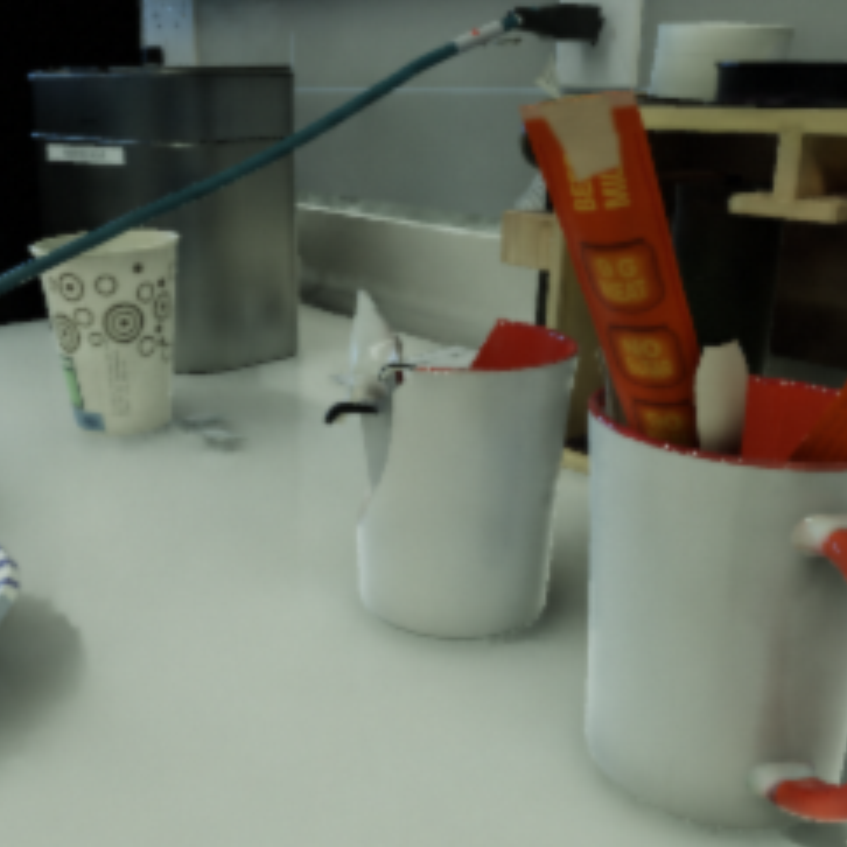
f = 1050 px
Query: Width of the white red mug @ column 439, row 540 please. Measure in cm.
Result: 6.6 centimetres
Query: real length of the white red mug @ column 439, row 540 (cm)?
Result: 12.4 centimetres
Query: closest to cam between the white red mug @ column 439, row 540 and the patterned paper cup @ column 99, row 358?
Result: the white red mug
